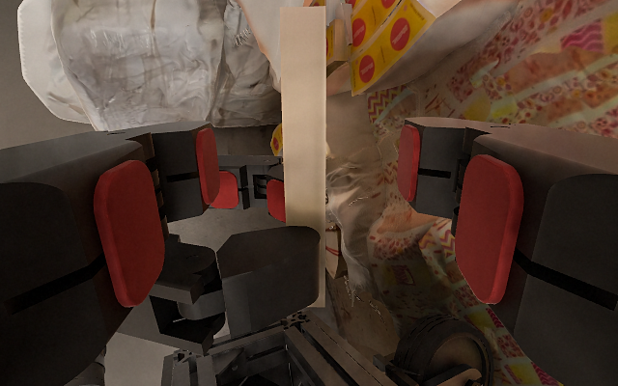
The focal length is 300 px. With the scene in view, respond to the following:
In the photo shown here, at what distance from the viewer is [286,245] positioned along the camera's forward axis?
15.4 cm

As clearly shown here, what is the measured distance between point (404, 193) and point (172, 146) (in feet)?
0.345

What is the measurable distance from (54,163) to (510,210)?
0.092 meters

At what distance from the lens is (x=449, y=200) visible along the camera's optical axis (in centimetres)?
12.6

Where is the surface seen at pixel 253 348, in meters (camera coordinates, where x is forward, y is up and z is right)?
(0.356, -0.184, -0.065)

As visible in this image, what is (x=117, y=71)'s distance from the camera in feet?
2.112

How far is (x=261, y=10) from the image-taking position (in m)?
0.510

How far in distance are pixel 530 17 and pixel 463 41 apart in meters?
0.072

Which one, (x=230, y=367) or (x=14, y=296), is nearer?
(x=14, y=296)

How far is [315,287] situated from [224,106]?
768 mm

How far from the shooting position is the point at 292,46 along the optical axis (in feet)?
0.489

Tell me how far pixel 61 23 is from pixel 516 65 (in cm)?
74.6

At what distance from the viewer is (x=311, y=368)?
291 mm

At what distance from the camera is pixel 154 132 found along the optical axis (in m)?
0.119

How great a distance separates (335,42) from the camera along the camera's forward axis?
0.447 metres

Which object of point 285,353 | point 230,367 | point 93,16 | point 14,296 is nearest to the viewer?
point 14,296

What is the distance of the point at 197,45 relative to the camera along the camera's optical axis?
0.617m

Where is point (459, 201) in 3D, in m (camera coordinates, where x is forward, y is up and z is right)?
(0.111, -0.003, 0.055)

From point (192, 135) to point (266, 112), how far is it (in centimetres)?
81.7

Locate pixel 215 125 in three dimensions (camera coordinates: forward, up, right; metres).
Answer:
(0.924, 0.205, -0.285)

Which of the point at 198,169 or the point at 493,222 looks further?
the point at 198,169

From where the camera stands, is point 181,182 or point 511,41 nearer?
point 181,182

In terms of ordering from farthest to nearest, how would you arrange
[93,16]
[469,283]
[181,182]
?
[93,16]
[181,182]
[469,283]
